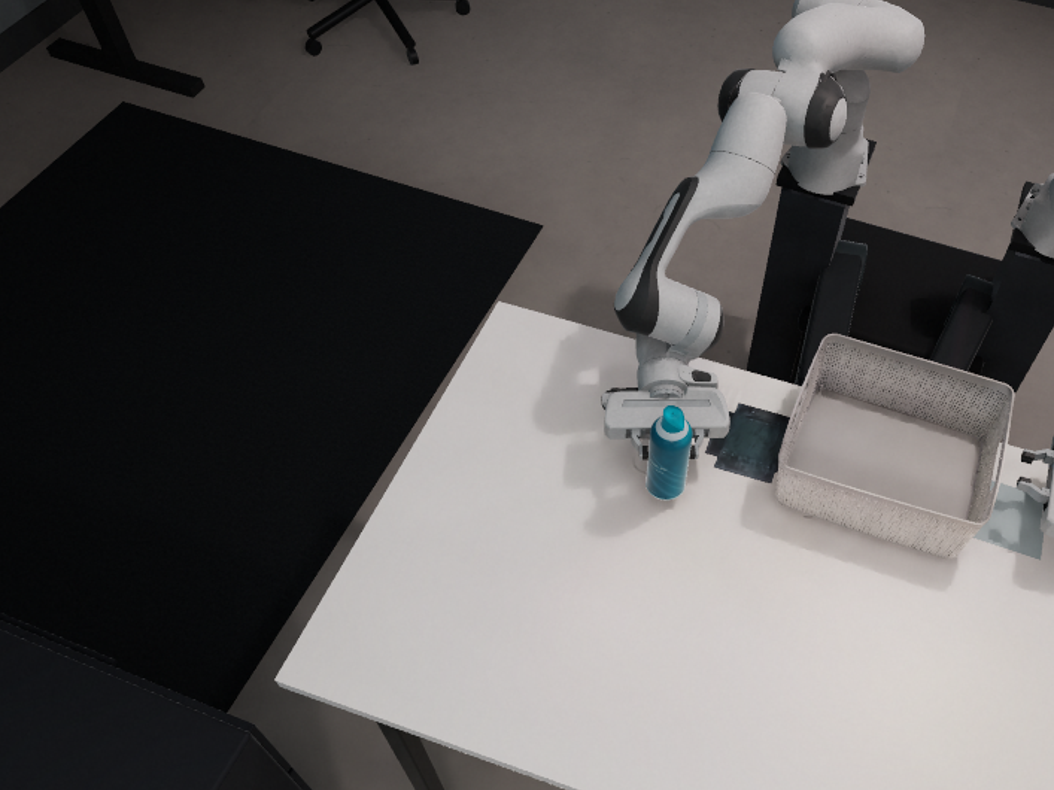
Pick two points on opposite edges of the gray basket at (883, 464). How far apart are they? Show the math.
Actual size ≈ 32.1 cm
Edges: (869, 536), (922, 358)
Size in pixels = √((922 − 869)² + (536 − 358)²) = 186 px
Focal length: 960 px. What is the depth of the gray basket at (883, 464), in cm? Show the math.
Distance = focal length × actual size / size in pixels = 960 × 32.1 / 186 = 165.7 cm
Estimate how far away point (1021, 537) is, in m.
1.576
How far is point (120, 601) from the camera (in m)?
2.253
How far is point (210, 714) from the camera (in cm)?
143.1
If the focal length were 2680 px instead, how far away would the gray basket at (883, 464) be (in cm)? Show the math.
Distance = focal length × actual size / size in pixels = 2680 × 32.1 / 186 = 462.5 cm
